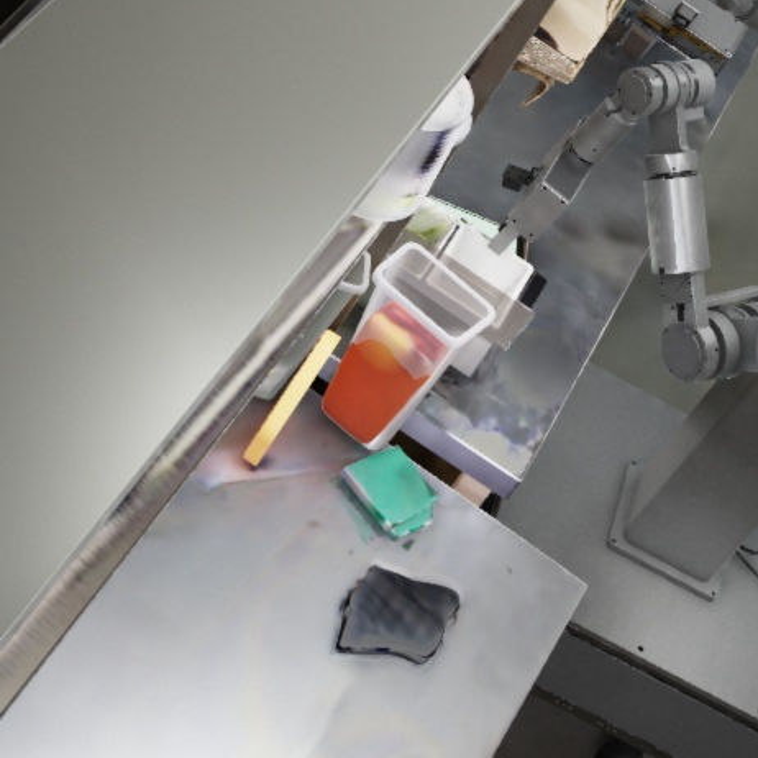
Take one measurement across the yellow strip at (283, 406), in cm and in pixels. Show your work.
True size ≈ 17.7 cm
Endpoints: (248, 460), (333, 333)
Size in pixels = sqrt((333 - 248)^2 + (460 - 333)^2) = 153 px
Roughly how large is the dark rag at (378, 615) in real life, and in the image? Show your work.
True size ≈ 12.1 cm
Endpoints: (344, 604), (442, 635)
Size in pixels = sqrt((442 - 344)^2 + (635 - 604)^2) = 103 px
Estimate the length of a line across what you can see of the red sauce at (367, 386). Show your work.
True size ≈ 9.2 cm
Endpoints: (339, 362), (398, 413)
Size in pixels = sqrt((398 - 339)^2 + (413 - 362)^2) = 78 px
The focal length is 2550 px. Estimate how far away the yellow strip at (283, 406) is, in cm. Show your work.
Depth = focal length * true size / size in pixels = 2550 * 17.7 / 153 = 295.0 cm
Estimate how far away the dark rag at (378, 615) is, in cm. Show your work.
Depth = focal length * true size / size in pixels = 2550 * 12.1 / 103 = 299.6 cm
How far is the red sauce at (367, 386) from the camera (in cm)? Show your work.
Depth = focal length * true size / size in pixels = 2550 * 9.2 / 78 = 300.8 cm
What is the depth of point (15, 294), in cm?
171.1
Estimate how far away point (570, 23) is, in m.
2.811
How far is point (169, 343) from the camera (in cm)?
174.9
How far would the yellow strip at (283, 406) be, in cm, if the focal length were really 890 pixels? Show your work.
Depth = focal length * true size / size in pixels = 890 * 17.7 / 153 = 103.0 cm
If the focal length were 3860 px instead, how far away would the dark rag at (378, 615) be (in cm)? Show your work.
Depth = focal length * true size / size in pixels = 3860 * 12.1 / 103 = 453.5 cm
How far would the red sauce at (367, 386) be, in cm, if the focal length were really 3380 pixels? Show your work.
Depth = focal length * true size / size in pixels = 3380 * 9.2 / 78 = 398.7 cm
